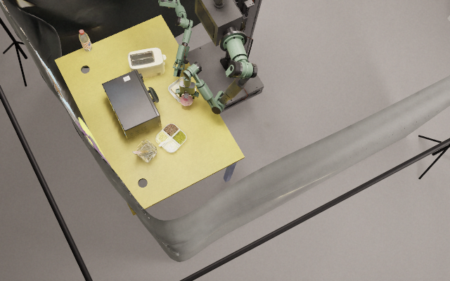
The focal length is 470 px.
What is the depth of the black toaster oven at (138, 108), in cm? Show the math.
Physical span ~ 38.5 cm
Edges: (122, 75), (148, 130)
Span in the image = sqrt((148 - 122)**2 + (130 - 75)**2) = 61 px
Distance from the camera = focal length * physical span / span in the image = 470 * 38.5 / 61 = 296.6 cm
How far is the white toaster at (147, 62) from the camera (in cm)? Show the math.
Physical span ~ 24.3 cm
Edges: (129, 66), (165, 59)
Span in the image = sqrt((165 - 129)**2 + (66 - 59)**2) = 37 px
Distance from the camera = focal length * physical span / span in the image = 470 * 24.3 / 37 = 308.7 cm
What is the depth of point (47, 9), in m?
3.061
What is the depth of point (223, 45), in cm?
273.7
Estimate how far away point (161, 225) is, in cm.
180.1
